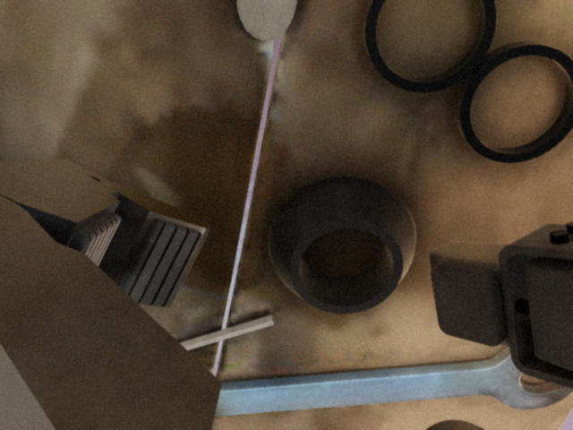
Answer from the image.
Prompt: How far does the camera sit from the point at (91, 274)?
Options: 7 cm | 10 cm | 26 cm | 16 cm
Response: 7 cm

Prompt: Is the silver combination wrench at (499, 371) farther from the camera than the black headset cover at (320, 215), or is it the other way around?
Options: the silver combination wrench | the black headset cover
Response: the silver combination wrench

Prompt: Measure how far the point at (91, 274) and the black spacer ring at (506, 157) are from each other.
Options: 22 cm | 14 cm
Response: 14 cm

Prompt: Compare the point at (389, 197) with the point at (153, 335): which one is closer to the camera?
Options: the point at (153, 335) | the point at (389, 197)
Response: the point at (153, 335)

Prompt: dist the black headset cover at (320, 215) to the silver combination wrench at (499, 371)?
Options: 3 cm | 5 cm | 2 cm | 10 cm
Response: 10 cm

